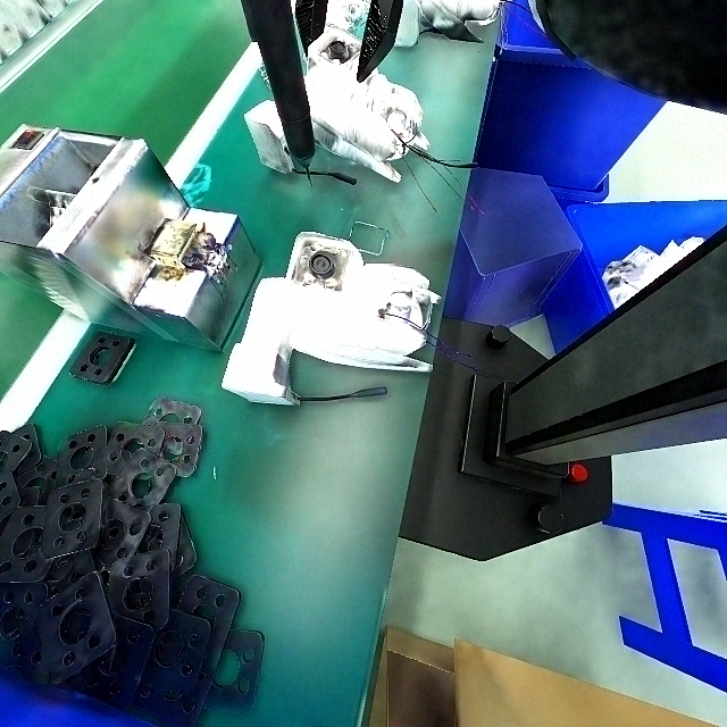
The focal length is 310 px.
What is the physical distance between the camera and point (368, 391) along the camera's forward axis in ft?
1.082

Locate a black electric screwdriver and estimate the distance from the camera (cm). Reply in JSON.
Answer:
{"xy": [281, 32], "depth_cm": 27.3}

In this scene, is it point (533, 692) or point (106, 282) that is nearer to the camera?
point (106, 282)

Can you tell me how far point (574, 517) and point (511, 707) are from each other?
1.182ft

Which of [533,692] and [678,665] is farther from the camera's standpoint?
[678,665]

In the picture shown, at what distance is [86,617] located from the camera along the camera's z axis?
250 mm

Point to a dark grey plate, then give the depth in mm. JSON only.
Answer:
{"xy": [174, 431], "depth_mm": 326}

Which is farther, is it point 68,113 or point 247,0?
point 68,113

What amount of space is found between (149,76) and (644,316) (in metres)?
0.903

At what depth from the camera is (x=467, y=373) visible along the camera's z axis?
0.825m

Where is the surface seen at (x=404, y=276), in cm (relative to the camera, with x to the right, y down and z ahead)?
(4.3, -9.0, 32.4)

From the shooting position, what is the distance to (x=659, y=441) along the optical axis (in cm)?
35.7

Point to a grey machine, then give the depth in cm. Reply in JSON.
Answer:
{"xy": [66, 237], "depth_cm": 23.8}

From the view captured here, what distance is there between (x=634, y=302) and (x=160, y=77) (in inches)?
34.28

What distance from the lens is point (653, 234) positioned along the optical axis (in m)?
1.099

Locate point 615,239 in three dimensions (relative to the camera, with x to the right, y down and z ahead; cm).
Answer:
(89.5, -44.3, 111.3)

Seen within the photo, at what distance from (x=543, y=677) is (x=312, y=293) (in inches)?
31.13

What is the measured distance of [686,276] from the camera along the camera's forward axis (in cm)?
28.9

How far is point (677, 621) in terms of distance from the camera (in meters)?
0.700

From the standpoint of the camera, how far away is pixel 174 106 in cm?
55.7
